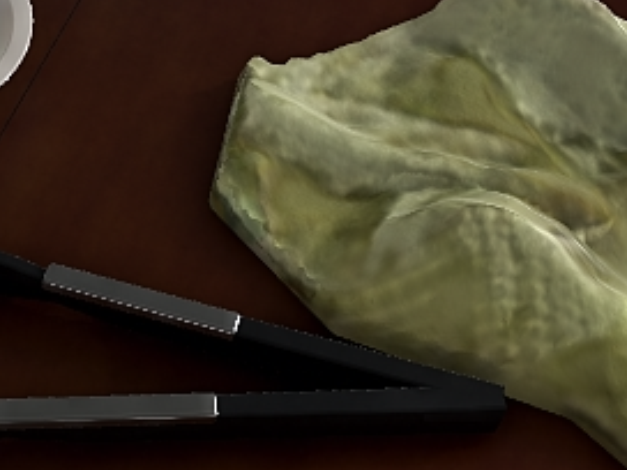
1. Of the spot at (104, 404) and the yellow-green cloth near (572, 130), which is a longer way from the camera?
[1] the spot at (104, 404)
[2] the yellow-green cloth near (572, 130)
2
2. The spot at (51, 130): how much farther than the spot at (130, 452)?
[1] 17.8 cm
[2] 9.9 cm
2
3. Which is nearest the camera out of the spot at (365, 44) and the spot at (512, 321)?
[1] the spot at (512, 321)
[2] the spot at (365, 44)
1
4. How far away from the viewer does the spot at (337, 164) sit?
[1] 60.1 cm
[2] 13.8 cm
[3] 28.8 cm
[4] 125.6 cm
1
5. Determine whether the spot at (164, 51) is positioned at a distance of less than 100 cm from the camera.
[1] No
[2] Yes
2
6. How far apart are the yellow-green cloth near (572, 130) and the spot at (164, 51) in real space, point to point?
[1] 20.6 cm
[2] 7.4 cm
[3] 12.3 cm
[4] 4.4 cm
1
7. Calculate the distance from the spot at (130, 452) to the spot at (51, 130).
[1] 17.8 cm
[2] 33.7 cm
1
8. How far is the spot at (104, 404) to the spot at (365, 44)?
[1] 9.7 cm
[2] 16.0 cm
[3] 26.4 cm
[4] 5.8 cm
3
